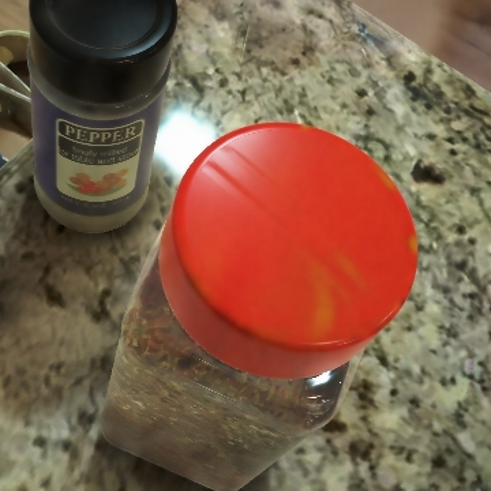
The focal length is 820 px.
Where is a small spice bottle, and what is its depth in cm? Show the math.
Pixel: (112, 182)
Edges: (33, 133), (155, 145)
Size in the image = sqrt((155 - 33)**2 + (145 - 133)**2) = 123 px
True size ~ 4.3 cm
Depth = focal length * true size / size in the image = 820 * 4.3 / 123 = 28.7 cm
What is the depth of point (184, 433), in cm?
24.2
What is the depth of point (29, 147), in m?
0.347
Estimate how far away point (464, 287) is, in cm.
34.8
